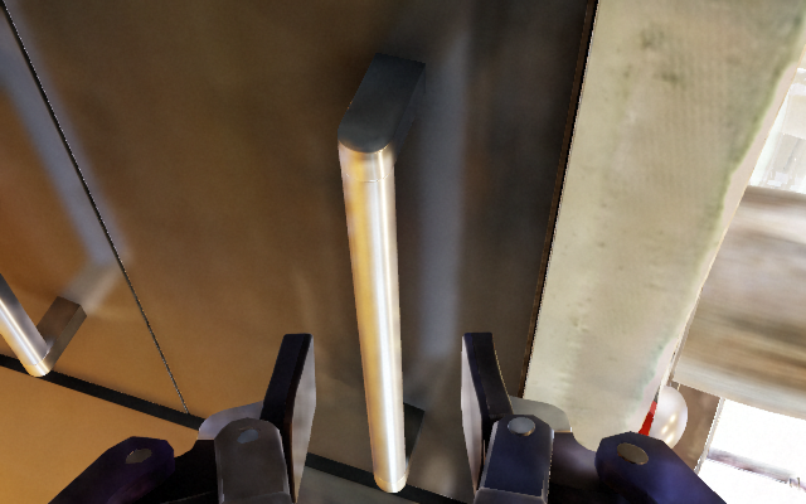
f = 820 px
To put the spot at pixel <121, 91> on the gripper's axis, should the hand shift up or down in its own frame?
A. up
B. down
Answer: A. up
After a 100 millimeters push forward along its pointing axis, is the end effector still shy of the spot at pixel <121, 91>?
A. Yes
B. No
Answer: B. No
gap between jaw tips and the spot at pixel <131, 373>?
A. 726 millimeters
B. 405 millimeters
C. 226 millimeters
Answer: C. 226 millimeters
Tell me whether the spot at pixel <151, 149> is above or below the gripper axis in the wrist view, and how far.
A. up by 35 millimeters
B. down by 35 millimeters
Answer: A. up by 35 millimeters
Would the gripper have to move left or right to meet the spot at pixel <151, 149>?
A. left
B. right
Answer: A. left
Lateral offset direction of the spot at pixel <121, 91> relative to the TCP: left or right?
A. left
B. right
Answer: A. left
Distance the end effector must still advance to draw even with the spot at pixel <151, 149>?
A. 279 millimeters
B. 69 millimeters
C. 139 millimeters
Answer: B. 69 millimeters
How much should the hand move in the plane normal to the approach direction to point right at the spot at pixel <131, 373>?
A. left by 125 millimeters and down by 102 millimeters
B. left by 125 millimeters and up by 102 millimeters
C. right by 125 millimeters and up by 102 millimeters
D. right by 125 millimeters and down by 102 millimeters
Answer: A. left by 125 millimeters and down by 102 millimeters
